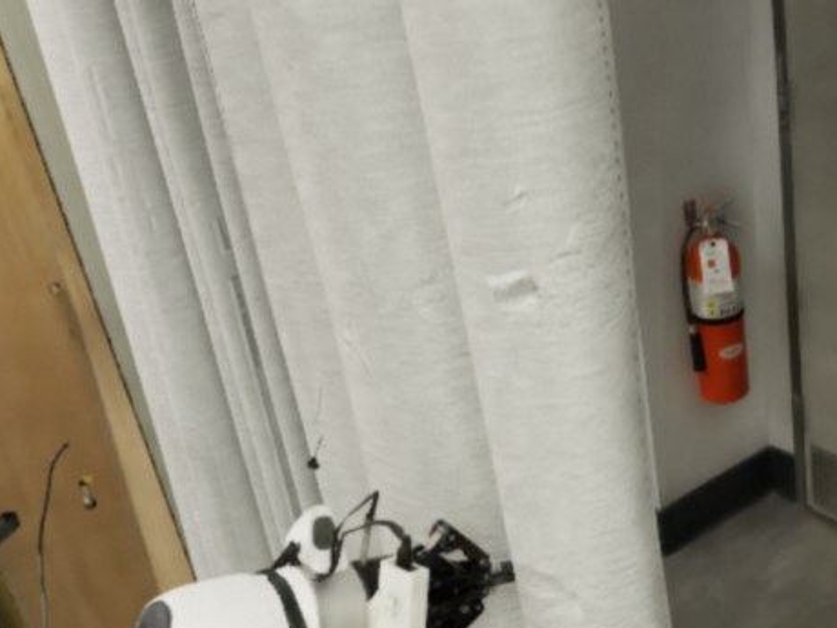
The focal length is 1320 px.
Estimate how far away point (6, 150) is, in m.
2.440
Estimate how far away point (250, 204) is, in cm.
137.6
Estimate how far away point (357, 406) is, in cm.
132.8
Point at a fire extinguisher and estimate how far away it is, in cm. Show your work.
Position in the image: (717, 337)
Opposite edges: (706, 207), (720, 404)
Apparent size = sqrt((720 - 706)**2 + (404 - 207)**2) = 197 px
Real size ~ 50.1 cm
Distance from the camera = focal length * real size / apparent size = 1320 * 50.1 / 197 = 335.7 cm
